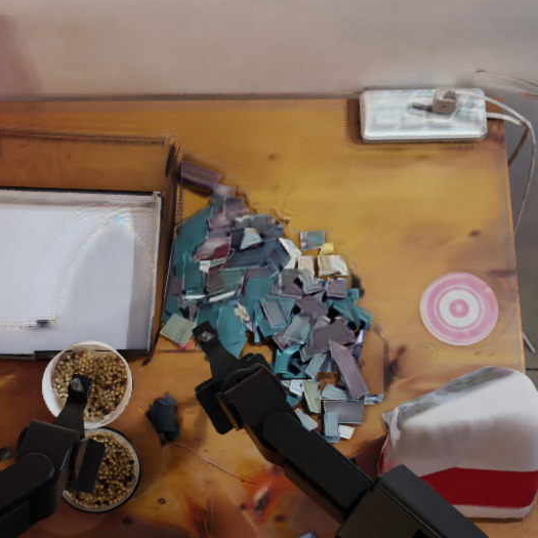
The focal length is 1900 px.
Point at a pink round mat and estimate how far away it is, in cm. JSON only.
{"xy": [457, 315], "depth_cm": 261.3}
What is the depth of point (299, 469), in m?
2.297
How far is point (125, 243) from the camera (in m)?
2.667
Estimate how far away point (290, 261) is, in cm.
264.4
